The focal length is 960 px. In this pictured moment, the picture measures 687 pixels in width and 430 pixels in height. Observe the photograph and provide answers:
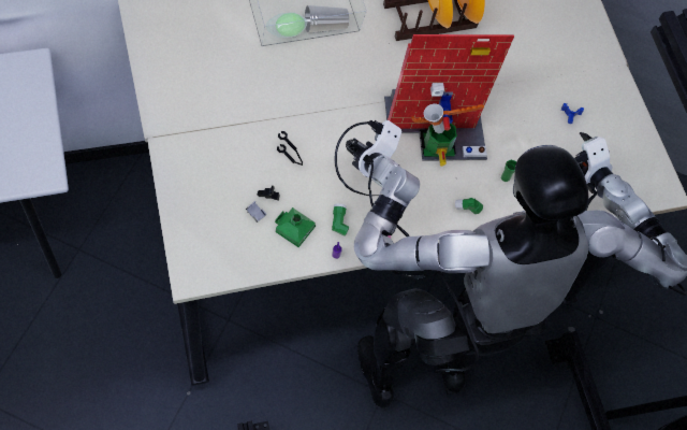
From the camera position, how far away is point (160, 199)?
2095 millimetres

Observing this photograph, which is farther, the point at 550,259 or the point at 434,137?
the point at 434,137

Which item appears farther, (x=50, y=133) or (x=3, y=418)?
(x=3, y=418)

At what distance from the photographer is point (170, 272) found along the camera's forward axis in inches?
79.61

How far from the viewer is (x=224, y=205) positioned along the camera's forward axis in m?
2.104

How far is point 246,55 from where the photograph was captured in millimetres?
2285

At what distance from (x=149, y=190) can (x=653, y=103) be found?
1.583m

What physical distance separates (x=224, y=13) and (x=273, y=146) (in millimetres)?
390

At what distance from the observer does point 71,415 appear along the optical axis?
2632 millimetres

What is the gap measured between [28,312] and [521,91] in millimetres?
1518

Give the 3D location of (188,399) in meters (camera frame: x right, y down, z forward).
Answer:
(-0.436, 0.517, 2.685)

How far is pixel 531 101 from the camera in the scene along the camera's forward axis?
7.578 ft

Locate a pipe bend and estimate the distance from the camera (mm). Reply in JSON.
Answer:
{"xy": [339, 220], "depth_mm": 2088}

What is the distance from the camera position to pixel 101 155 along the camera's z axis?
2.968 metres

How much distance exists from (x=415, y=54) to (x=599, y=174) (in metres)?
0.466

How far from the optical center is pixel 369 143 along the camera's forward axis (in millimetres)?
2013

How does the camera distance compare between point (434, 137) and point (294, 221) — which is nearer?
point (294, 221)

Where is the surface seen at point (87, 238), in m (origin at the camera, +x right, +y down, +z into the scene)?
(-0.768, 0.069, 2.867)
